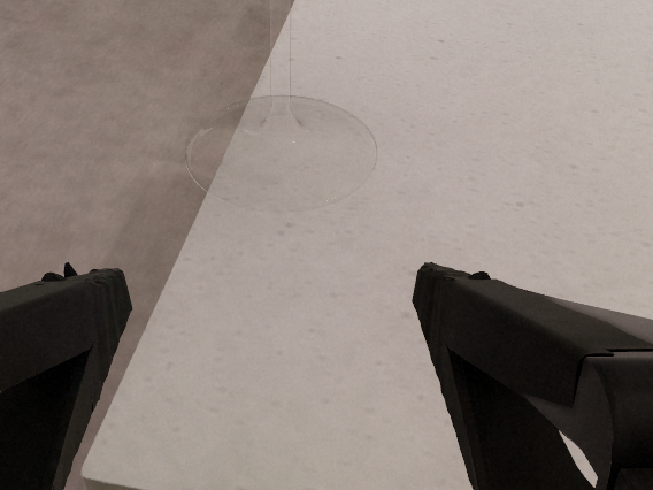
The surface at column 301, row 399 appears at a camera distance of 8 inches.
From the look of it, the wine glass @ column 286, row 139 is 11 inches from the camera.
The range from the camera to the surface at column 264, row 359 is 8 inches.
The surface at column 261, row 313 is at a depth of 9 inches.
Subtracting the depth of the surface at column 576, row 469 from that of the surface at column 128, row 239 gives 57 inches.
The z-distance from the camera to the surface at column 275, row 226 is 10 inches.
From the look of it, the surface at column 496, row 52 is 14 inches from the camera.
